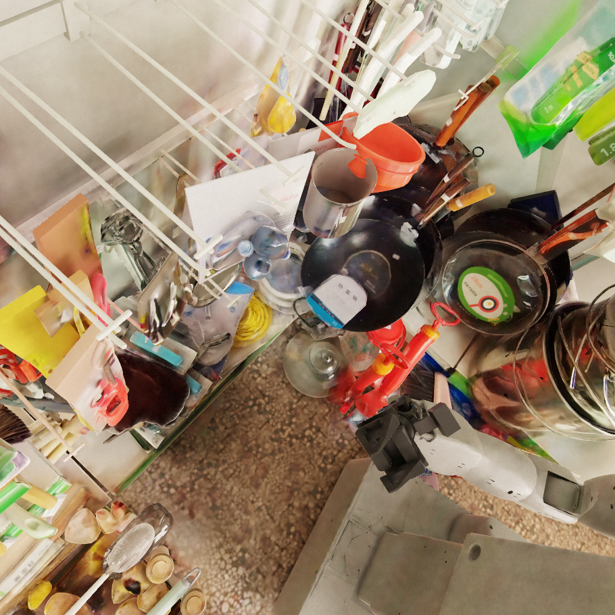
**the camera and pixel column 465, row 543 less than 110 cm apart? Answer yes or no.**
Yes

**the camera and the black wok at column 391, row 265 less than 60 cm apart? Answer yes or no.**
No

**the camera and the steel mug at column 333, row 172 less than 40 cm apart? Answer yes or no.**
No

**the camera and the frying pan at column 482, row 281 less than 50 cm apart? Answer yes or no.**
No

